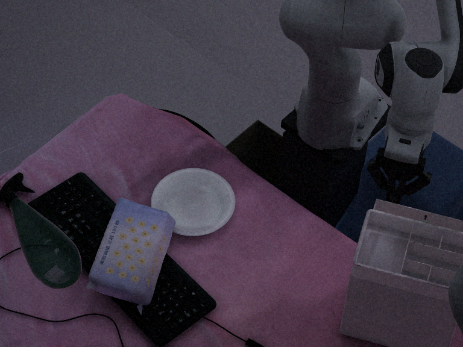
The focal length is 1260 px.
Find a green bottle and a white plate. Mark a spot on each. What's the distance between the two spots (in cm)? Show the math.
Green bottle: at (37, 247), depth ~ 252.1 cm
White plate: at (177, 195), depth ~ 271.2 cm
Offset in the image plane ~ 29.0 cm
Depth offset = 271.2 - 252.1 = 19.1 cm
Straight-line distance = sqrt(offset in the image plane**2 + depth offset**2) = sqrt(29.0**2 + 19.1**2) = 34.7 cm
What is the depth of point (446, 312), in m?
2.352
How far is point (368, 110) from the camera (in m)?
2.809
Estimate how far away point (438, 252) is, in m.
2.358
